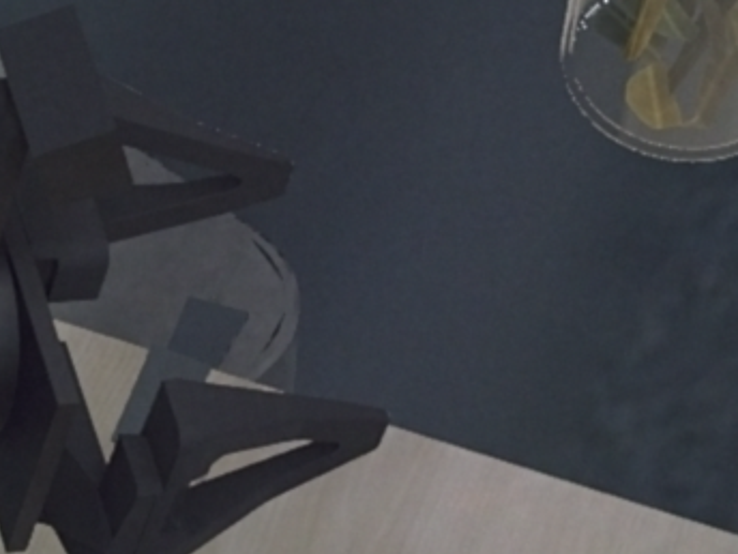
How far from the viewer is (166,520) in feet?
4.134

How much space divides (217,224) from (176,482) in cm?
88.1

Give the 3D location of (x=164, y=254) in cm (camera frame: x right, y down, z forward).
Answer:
(-9.0, -1.0, 209.9)

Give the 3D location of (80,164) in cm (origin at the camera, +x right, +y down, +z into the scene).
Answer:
(-7.2, -2.8, 119.3)

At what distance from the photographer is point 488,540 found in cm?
155.1

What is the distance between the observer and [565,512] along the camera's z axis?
155.9 cm

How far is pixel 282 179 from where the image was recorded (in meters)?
1.335

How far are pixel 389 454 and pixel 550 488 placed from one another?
0.177 feet

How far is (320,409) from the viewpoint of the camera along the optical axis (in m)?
1.260

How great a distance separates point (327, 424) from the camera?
1262 millimetres

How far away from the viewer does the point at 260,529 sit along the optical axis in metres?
1.548

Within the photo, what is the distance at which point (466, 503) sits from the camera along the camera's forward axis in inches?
61.38

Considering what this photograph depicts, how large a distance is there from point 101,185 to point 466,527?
37.9cm

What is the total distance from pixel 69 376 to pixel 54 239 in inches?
1.81

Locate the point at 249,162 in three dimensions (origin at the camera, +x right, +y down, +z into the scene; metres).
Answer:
(-0.033, -0.032, 1.324)

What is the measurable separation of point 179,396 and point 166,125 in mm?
107

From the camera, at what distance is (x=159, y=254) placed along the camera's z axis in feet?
6.885
